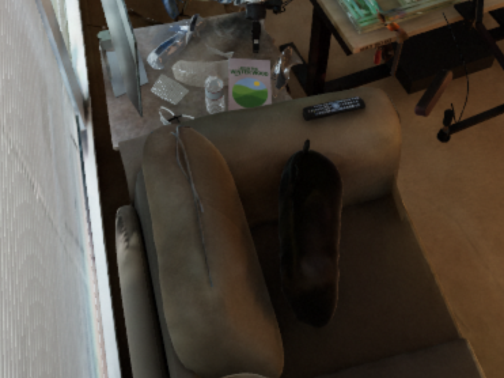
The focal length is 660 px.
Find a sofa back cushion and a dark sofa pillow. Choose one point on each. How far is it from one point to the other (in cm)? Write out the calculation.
Sofa back cushion: pixel (211, 231), depth ~ 172.9 cm
Dark sofa pillow: pixel (306, 211), depth ~ 186.5 cm
Difference in the image plane ~ 26.2 cm
Depth difference = 186.5 - 172.9 = 13.6 cm
Distance = sqrt(difference in the image plane**2 + depth difference**2) = sqrt(26.2**2 + 13.6**2) = 29.5 cm
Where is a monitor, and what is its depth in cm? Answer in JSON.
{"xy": [127, 70], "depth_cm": 206.4}
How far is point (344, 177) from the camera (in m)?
2.146
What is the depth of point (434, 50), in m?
2.958
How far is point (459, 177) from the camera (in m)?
2.804
